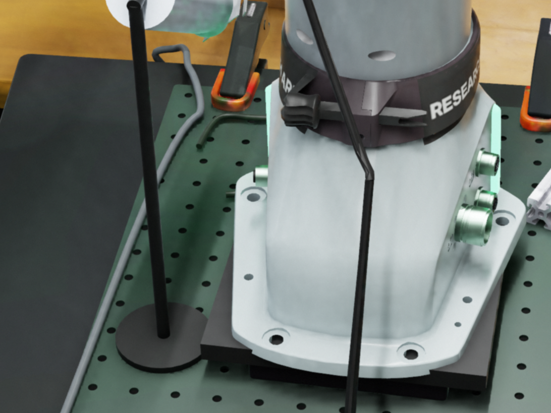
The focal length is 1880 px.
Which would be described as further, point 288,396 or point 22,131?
point 22,131

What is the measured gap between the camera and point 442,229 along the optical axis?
1093 millimetres

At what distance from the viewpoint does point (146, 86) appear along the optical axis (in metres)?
1.04

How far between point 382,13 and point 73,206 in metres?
0.33

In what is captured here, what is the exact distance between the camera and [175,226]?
1250mm

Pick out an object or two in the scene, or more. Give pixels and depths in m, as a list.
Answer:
- stand (174, 340): 1.156 m

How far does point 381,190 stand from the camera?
108.7 centimetres

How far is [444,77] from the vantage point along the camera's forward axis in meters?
1.09

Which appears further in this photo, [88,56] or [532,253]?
[88,56]

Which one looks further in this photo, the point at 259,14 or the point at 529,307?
the point at 259,14

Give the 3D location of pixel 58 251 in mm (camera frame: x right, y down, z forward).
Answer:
(-145, 30, 1251)

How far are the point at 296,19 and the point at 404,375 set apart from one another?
0.22 m

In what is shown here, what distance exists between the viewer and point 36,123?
136.5 cm

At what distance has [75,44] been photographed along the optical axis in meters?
1.58

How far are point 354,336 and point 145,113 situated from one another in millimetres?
174

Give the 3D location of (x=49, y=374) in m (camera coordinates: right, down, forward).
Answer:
(-0.139, 0.104, 1.159)

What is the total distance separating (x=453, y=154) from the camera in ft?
3.64

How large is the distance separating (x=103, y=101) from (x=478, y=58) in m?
0.36
